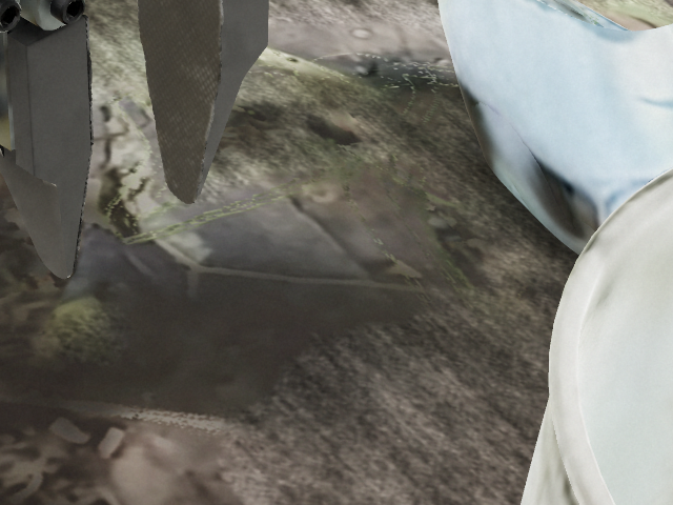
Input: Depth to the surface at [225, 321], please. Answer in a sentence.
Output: Seen from the camera, the surface at [225, 321] lies at a depth of 66.3cm.
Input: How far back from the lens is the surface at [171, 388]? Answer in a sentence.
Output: From the viewpoint of this photo, the surface at [171, 388] is 63.6cm away.
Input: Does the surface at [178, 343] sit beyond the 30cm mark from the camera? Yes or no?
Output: Yes.
